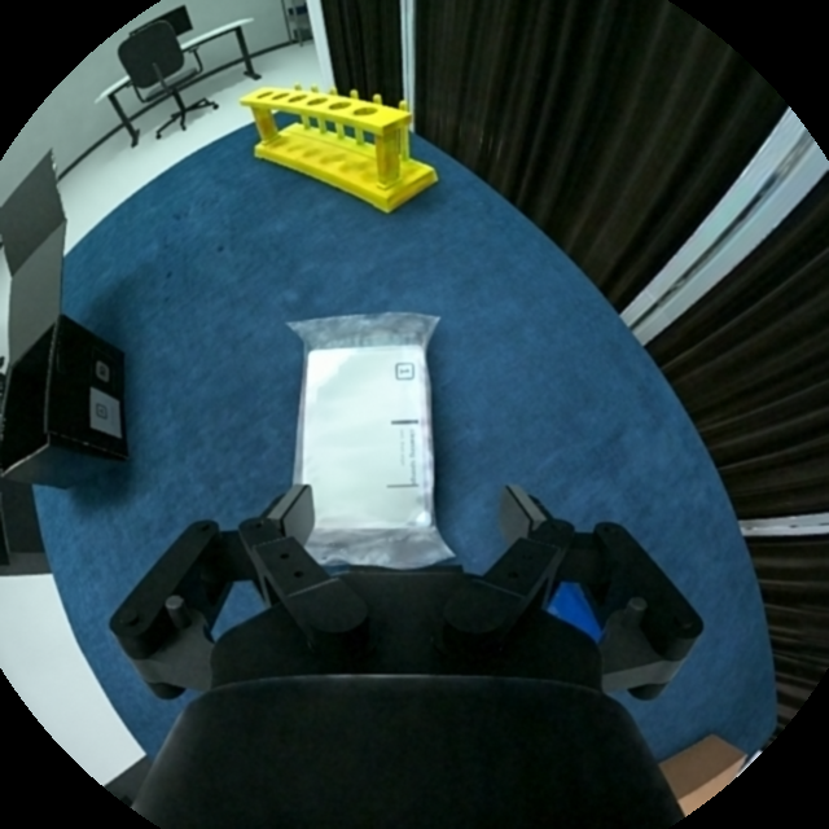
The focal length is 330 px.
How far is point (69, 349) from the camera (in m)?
0.15
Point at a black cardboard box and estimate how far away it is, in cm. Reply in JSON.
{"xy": [77, 439], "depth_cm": 14.5}
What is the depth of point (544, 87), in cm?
23.4
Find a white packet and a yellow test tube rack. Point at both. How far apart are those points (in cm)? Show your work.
White packet: pixel (373, 433), depth: about 17.5 cm
Yellow test tube rack: pixel (347, 163), depth: about 26.5 cm
Offset in the image plane: about 26.4 cm
Depth offset = 26.5 - 17.5 = 9.0 cm
Straight-line distance = sqrt(offset in the image plane^2 + depth offset^2) = sqrt(26.4^2 + 9.0^2) = 27.9 cm
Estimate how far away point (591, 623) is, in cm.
15.3
